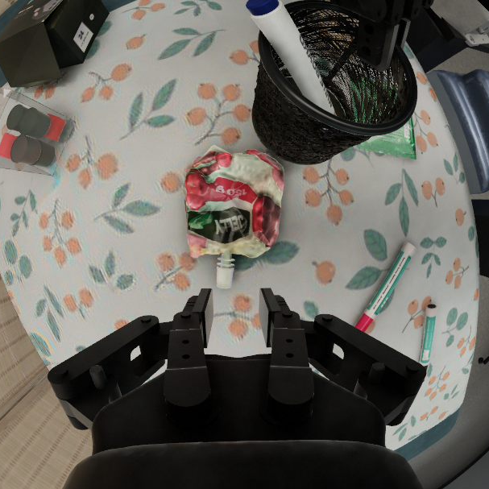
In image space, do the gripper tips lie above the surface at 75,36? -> No.
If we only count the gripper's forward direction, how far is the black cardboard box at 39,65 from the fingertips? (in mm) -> 69 millimetres from the fingertips.
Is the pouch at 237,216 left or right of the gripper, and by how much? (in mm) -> Estimate: 2 millimetres to the right.
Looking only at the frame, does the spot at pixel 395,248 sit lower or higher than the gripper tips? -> In the frame, the spot at pixel 395,248 appears higher than the gripper tips.
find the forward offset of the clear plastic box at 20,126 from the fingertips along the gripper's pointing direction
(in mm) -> Approx. 31 millimetres.
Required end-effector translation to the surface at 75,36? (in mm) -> 197 millimetres to the left, 291 millimetres up and 81 millimetres forward, relative to the hand.
